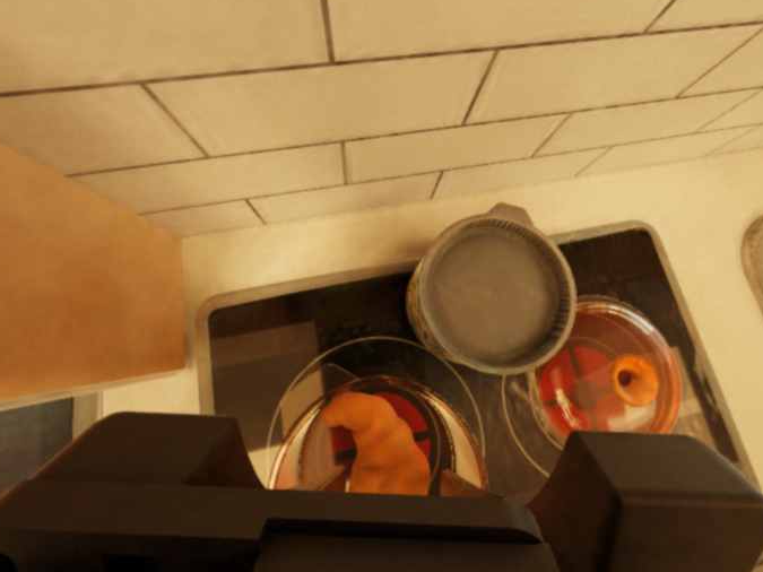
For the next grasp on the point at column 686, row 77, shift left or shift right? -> right
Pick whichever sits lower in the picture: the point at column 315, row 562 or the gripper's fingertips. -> the point at column 315, row 562
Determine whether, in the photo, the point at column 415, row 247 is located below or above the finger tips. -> above
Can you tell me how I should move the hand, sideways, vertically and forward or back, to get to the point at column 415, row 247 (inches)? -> 0.4 inches right, 3.1 inches up, 3.3 inches forward
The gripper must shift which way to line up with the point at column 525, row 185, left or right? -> right
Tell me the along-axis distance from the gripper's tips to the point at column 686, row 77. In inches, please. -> ~1.7 inches
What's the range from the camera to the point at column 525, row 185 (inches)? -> ~8.4 inches
